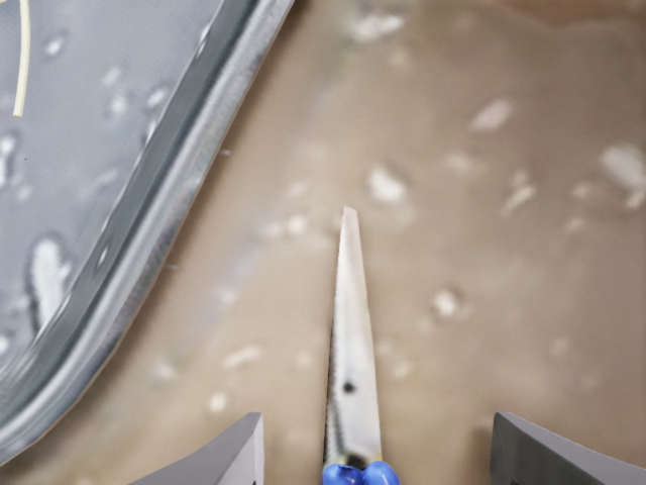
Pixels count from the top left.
- Guess how far the blue scissors at (353,345) is from the lens. [cm]
- 14.7 centimetres
- Distance of pixel (553,24) from the lens (cm)?
- 16.2 centimetres
- What's the camera's distance to pixel (207,456) (cm)?
- 10.3 centimetres
- What's the camera depth reading for pixel (311,172) (cm)?
- 15.6 centimetres
- Tell me: pixel (514,16) or pixel (105,255), which is nearer the camera?
- Pixel (105,255)
- How far is pixel (82,40) from me, looking through this camera (cm)?
- 15.7 centimetres
- For the log: distance between the blue scissors at (353,345) and pixel (514,16) (cm)?
- 8.7 centimetres
- Would you say pixel (27,87) sits under 30 centimetres away from the camera? Write 1 for yes and 0 for no.
- 1
